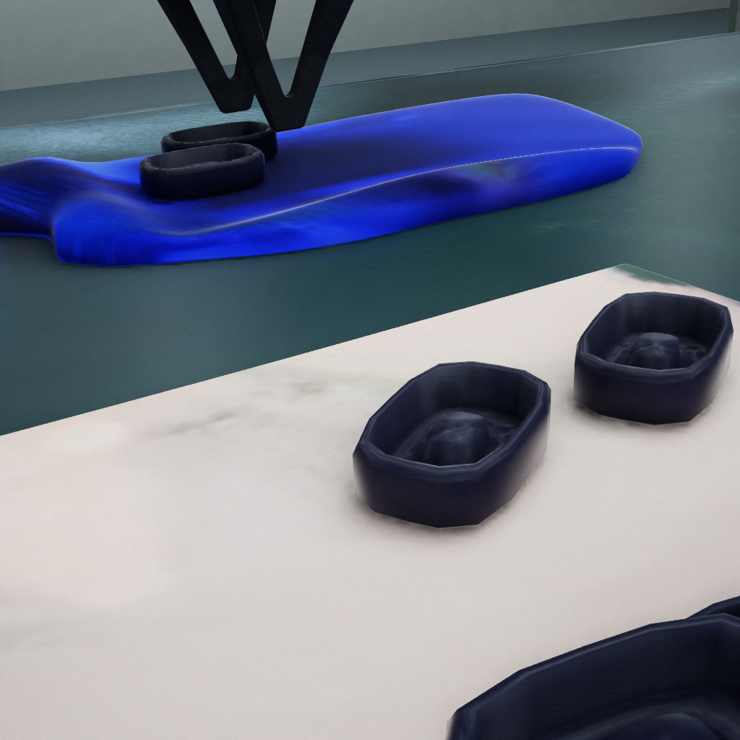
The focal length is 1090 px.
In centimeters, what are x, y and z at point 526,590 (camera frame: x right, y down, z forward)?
(2.7, 3.8, 18.9)

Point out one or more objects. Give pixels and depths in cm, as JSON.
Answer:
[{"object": "blue cloth", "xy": [352, 195], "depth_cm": 41.3}]

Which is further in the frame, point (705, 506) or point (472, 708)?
point (705, 506)

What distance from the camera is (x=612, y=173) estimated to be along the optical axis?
459 millimetres

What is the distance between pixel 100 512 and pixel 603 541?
9.8 centimetres

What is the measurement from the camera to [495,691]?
0.425 feet

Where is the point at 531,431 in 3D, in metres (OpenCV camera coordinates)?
(0.032, 0.012, 0.216)

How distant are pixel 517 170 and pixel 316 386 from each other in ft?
0.68

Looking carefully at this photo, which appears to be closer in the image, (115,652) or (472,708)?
(472,708)

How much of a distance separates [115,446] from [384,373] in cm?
6.8

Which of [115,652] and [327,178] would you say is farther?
[327,178]

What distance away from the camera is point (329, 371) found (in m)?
0.27

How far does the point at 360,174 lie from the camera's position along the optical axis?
457mm

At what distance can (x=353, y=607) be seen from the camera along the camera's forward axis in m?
0.19

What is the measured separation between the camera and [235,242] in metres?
0.39

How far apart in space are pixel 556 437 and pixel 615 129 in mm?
319

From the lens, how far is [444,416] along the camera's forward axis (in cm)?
23.9

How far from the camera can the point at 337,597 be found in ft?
0.62
